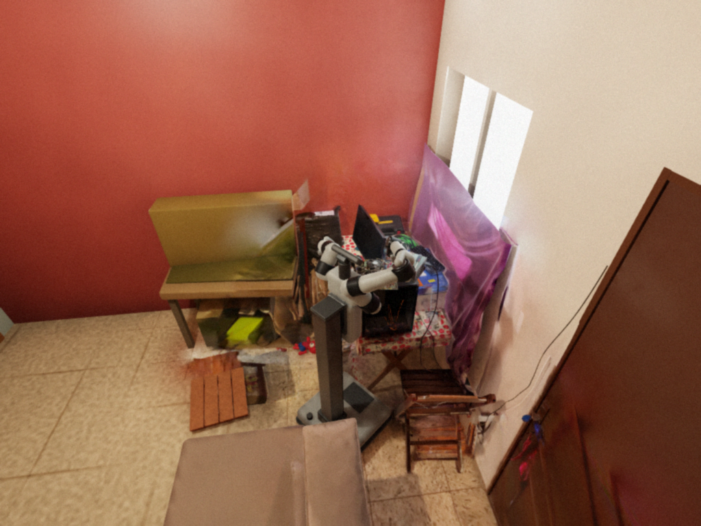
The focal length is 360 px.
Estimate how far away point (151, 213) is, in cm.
260.7
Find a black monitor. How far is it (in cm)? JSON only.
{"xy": [367, 233], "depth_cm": 245.5}
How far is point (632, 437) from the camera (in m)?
1.117
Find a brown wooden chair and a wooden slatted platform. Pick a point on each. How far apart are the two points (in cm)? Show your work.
Brown wooden chair: at (435, 394), depth ≈ 228.0 cm
Wooden slatted platform: at (211, 396), depth ≈ 267.4 cm
Offset across the image ≈ 157.7 cm
Depth offset = 267.4 − 228.0 = 39.4 cm
Distance = √(offset across the image² + depth offset²) = √(157.7² + 39.4²) = 162.5 cm
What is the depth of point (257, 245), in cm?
288.3
